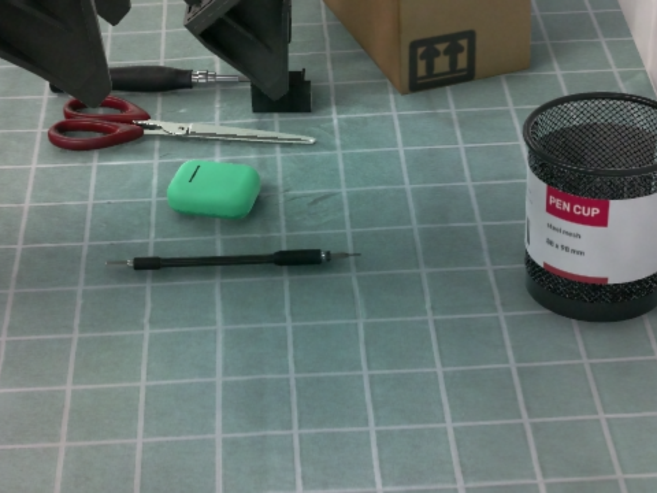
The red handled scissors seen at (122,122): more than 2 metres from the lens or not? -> no
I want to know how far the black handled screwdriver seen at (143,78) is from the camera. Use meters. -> about 1.177 metres
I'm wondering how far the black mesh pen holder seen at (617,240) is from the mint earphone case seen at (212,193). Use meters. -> about 0.252 metres
